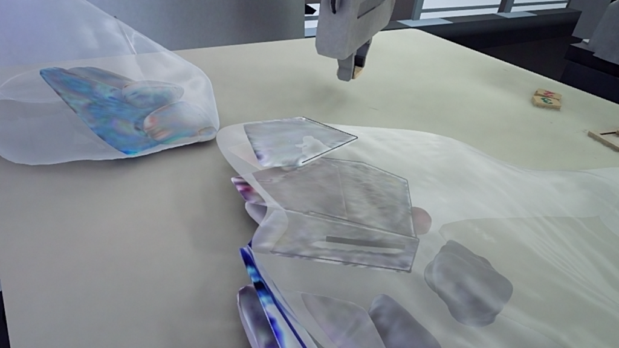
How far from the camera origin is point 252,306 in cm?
22.5

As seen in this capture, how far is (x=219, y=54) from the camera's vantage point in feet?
2.175

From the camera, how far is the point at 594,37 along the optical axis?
783 mm

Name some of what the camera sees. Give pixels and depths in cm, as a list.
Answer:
- number tile (551, 105): 60.1 cm
- wooden number puzzle board (612, 139): 52.8 cm

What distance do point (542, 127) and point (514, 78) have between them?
0.191 metres

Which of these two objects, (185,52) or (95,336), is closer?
(95,336)

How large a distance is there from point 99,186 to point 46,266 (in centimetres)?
9.1

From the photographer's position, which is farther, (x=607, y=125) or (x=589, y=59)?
(x=589, y=59)

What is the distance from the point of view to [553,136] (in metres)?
0.524

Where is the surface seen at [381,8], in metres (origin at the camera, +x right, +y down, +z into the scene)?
(0.091, -0.211, 0.525)

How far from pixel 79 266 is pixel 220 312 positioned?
0.343 ft

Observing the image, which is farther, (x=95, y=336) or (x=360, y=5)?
(x=360, y=5)

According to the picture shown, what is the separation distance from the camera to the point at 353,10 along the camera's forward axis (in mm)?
421

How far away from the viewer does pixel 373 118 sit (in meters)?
0.517

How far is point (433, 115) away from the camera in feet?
1.785

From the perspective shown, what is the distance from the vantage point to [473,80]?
674 mm

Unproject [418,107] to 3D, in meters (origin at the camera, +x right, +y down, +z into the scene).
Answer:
(0.148, -0.089, 0.559)

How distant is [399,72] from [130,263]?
0.522 m
